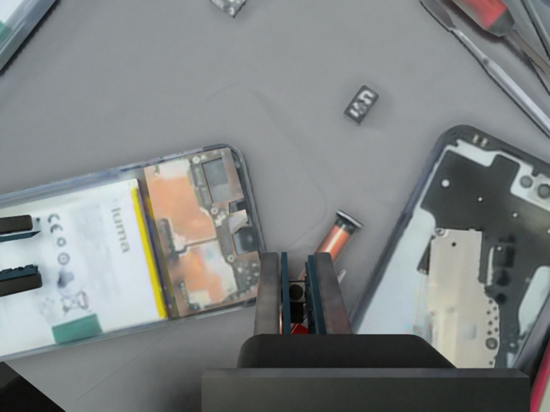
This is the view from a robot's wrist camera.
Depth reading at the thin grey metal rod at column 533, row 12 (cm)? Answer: The depth is 18.5 centimetres.
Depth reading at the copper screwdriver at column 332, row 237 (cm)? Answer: The depth is 17.9 centimetres.
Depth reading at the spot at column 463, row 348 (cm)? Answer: The depth is 18.1 centimetres.
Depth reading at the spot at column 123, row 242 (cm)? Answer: The depth is 18.3 centimetres.
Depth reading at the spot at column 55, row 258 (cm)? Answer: The depth is 18.4 centimetres.
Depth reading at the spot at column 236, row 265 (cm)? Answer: The depth is 18.4 centimetres.
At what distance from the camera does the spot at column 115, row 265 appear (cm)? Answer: The spot at column 115, row 265 sits about 18.3 centimetres away.
